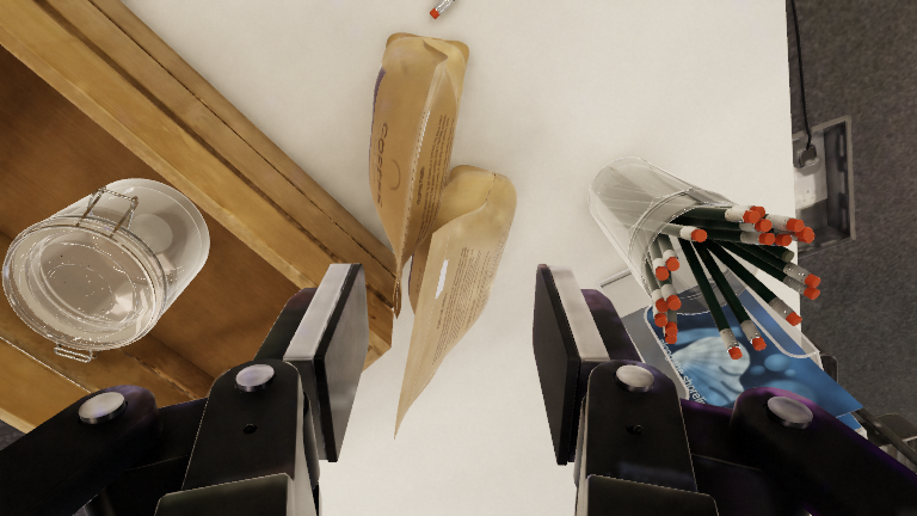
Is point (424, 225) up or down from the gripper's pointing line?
down
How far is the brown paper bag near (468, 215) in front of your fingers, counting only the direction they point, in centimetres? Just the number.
18.7
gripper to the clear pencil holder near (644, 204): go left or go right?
right
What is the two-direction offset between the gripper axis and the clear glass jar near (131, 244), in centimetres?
20.7 to the left; 7.4 down
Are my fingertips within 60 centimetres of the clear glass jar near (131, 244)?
Yes
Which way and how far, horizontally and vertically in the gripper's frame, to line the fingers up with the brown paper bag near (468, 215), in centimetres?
0.8 to the right; 4.7 down
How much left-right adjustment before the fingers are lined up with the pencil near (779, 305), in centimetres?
19.1 to the right
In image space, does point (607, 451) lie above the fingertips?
No
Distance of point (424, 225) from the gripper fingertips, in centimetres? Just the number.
18.7
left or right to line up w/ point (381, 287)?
left
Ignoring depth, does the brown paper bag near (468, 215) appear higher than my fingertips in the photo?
Yes
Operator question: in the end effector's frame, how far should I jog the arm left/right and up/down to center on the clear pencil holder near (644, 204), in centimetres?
12.5 to the right; 5.5 down
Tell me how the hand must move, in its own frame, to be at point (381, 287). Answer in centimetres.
5.5 to the left; 12.5 down; 24.6 forward
